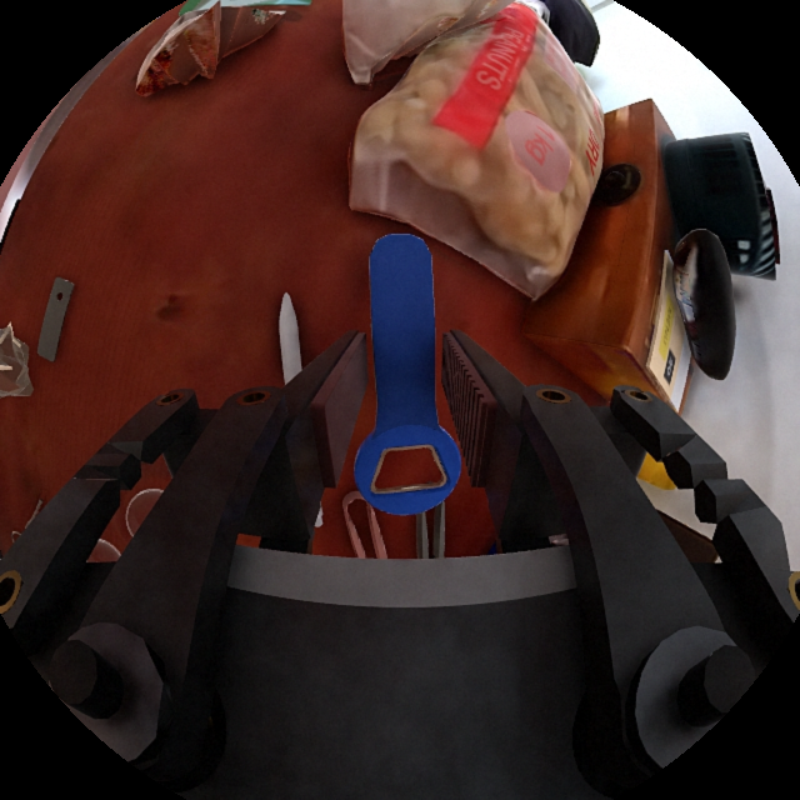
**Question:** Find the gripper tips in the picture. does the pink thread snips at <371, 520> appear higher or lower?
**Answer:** In the picture, the pink thread snips at <371, 520> appears lower than the gripper tips.

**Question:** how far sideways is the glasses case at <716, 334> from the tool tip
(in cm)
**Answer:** I'd say 21.6cm to the right.

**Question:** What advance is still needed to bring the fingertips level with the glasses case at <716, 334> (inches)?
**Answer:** Looks like 0.8in.

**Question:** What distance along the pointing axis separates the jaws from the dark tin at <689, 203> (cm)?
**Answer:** Around 5.8cm forward.

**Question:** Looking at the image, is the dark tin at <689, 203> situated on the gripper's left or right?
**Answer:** Right, judging by the image.

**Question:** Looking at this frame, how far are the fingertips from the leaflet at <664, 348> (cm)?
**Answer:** The gap is 18.3cm.

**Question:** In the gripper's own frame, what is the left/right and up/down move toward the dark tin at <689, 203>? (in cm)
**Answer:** Move the gripper 21.4cm to the right and 11.9cm up.

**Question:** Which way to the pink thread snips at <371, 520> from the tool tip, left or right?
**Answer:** Hmm, left.

